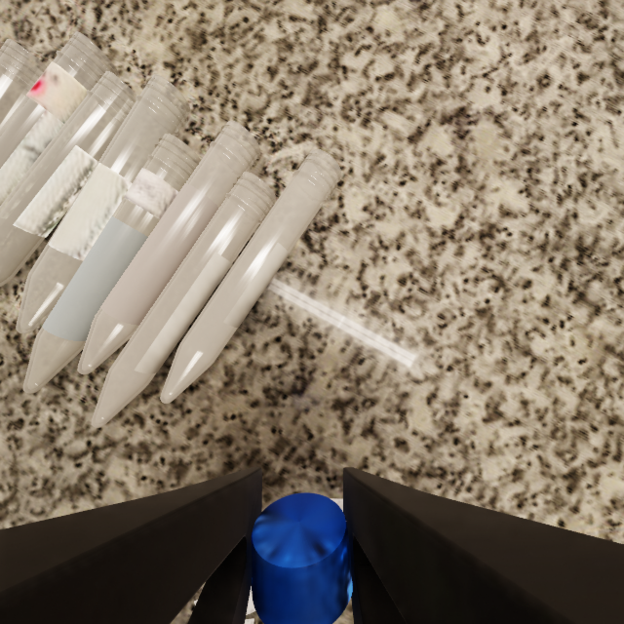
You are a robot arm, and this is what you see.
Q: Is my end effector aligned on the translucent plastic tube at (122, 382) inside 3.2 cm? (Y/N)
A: N
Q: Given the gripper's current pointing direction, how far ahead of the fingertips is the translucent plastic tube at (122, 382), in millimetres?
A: 32 mm
